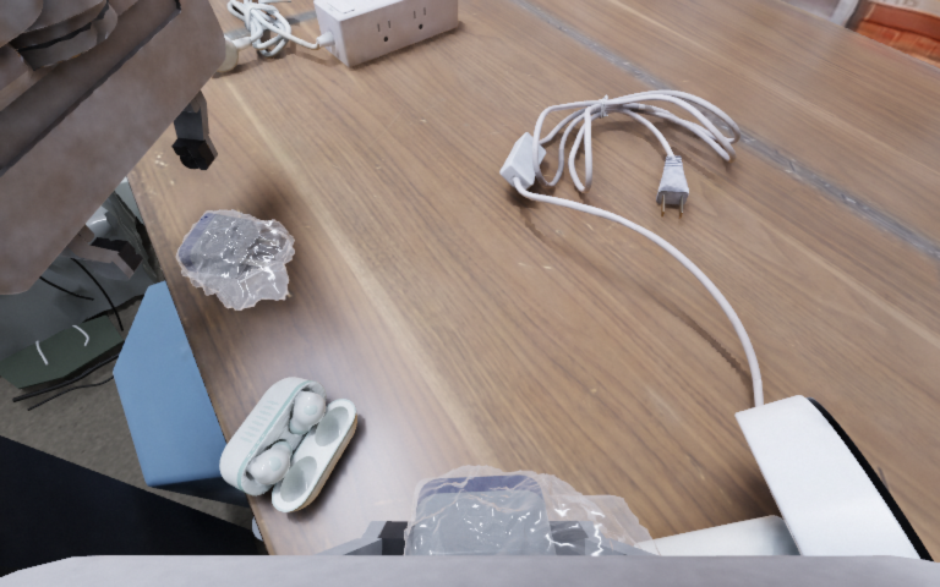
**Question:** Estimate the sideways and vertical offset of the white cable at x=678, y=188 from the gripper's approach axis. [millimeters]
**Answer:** 154 right / 185 up

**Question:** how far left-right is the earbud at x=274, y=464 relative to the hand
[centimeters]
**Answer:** 9.6 left

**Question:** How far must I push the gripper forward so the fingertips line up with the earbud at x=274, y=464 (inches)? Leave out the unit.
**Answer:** 2.6

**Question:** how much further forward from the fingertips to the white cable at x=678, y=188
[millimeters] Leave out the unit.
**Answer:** 173

